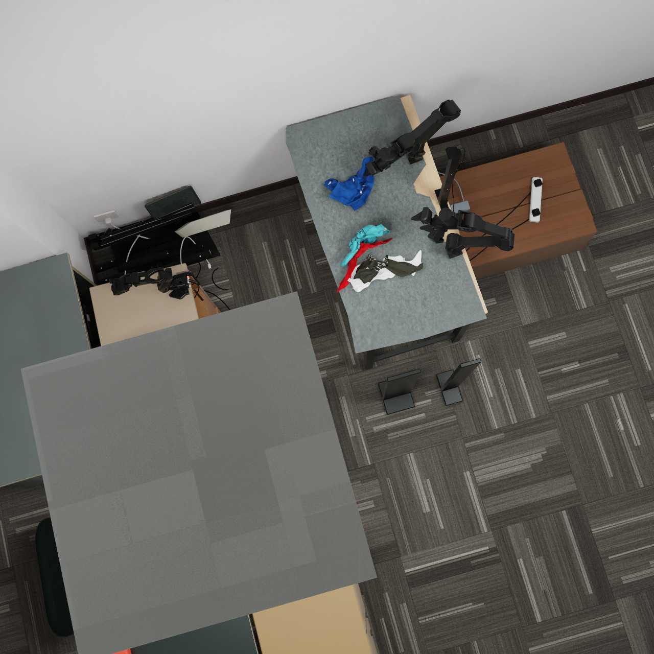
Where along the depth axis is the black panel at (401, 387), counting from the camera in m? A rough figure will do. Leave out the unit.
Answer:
4.0
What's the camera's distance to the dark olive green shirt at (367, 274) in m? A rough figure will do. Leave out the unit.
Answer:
3.7
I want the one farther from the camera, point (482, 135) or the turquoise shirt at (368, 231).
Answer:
point (482, 135)
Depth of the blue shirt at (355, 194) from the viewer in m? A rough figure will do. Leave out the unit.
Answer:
3.8
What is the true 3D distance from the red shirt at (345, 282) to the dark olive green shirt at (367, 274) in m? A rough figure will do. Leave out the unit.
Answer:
0.1
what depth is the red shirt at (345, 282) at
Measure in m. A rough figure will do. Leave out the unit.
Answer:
3.7
